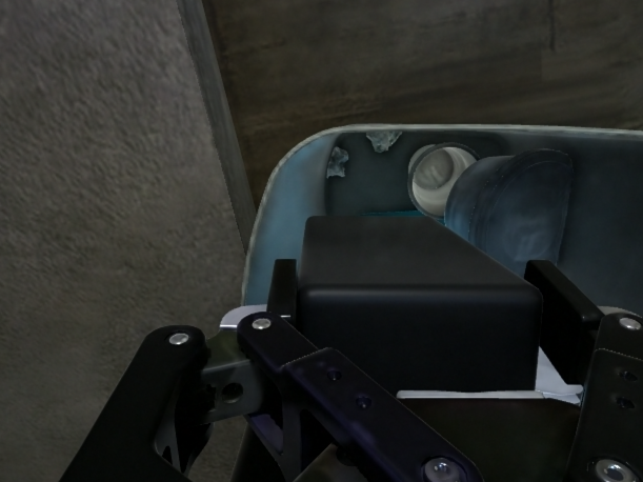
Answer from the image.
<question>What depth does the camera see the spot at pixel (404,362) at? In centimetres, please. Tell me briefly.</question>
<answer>14.7 cm, roughly.</answer>
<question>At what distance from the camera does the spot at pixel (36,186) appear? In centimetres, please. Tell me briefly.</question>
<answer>Looks like 53.4 cm.</answer>
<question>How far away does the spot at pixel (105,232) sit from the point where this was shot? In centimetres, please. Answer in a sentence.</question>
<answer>It's 55.1 cm away.</answer>
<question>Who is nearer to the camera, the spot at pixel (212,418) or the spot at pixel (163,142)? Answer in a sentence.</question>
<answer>The spot at pixel (212,418) sits closer.</answer>
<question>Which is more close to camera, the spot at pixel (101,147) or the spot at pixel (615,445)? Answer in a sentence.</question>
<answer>The spot at pixel (615,445) is nearer the lens.</answer>
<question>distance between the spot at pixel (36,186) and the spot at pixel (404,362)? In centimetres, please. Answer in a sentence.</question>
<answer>They're about 52.2 cm apart.</answer>
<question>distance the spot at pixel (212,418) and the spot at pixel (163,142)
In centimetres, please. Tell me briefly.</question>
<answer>Around 44.9 cm, point to point.</answer>
